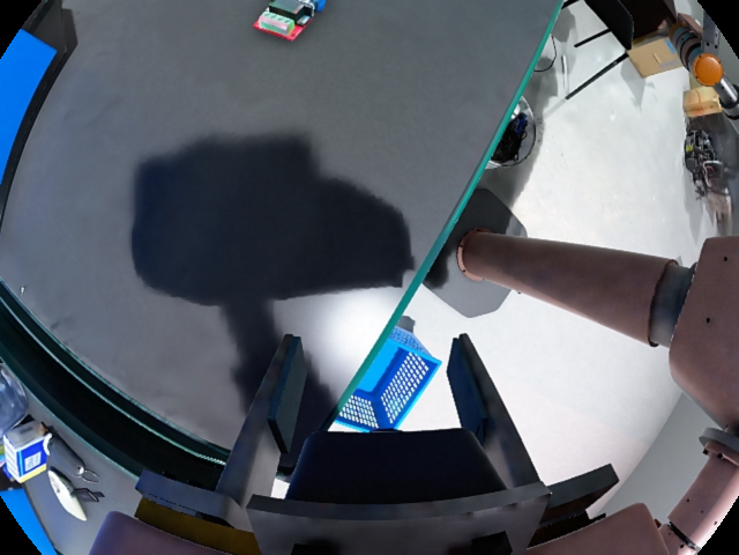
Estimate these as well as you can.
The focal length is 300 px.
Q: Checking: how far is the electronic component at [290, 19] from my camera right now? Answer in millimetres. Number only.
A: 129
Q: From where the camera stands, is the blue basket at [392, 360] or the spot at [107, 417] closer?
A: spot at [107, 417]
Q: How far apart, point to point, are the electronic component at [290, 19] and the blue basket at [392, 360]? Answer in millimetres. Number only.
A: 1152
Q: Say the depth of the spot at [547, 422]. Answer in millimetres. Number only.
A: 1454
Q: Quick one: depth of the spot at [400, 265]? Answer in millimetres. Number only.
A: 179
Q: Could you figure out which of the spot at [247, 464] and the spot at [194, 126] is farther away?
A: spot at [194, 126]
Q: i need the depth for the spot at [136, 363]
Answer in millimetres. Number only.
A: 160
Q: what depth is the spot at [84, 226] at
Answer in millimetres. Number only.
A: 136
